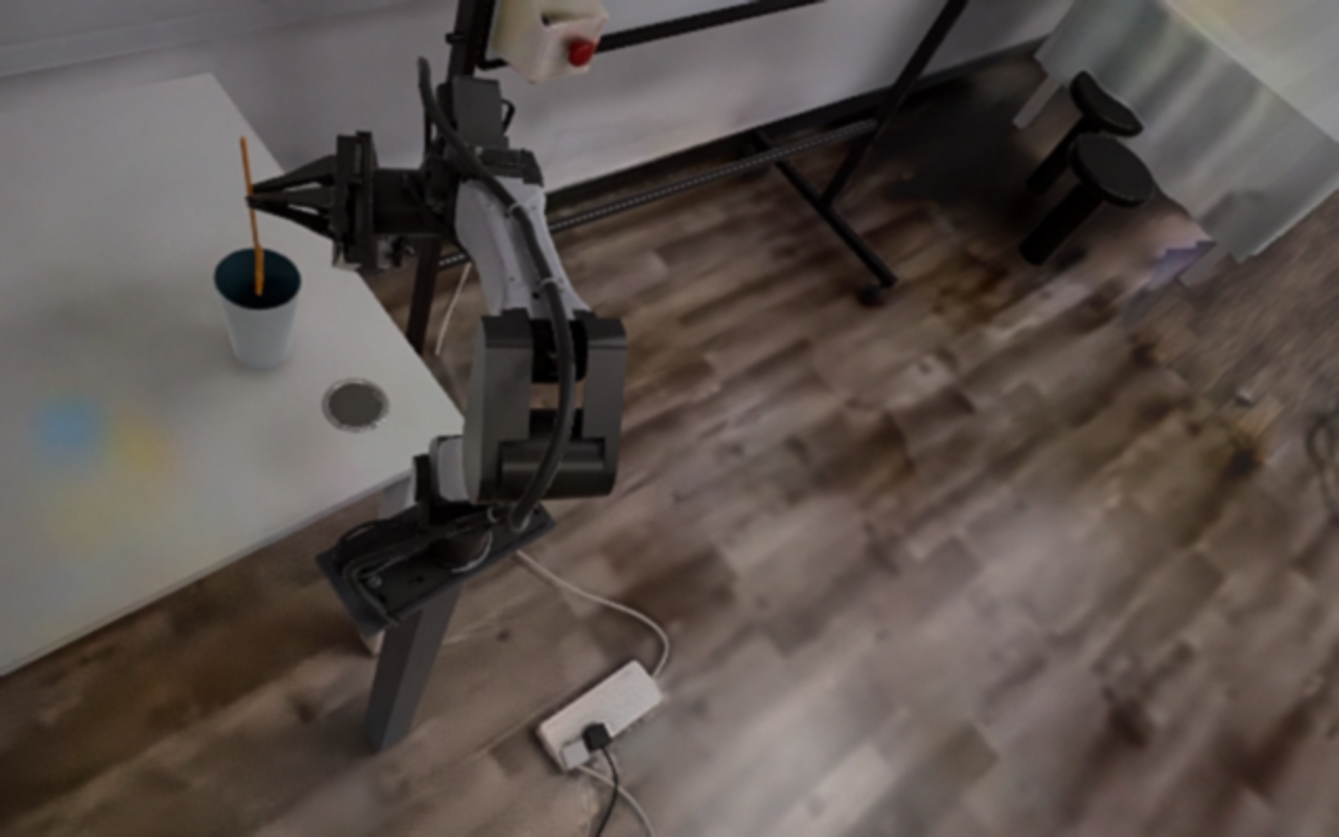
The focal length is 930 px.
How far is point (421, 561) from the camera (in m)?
0.91
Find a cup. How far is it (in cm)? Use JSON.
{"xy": [260, 317], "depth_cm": 89.7}
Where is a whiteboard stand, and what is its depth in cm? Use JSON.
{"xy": [925, 49], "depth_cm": 210.5}
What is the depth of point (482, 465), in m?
0.57
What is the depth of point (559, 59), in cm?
117.8
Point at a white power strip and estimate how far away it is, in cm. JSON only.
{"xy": [624, 689], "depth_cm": 168.3}
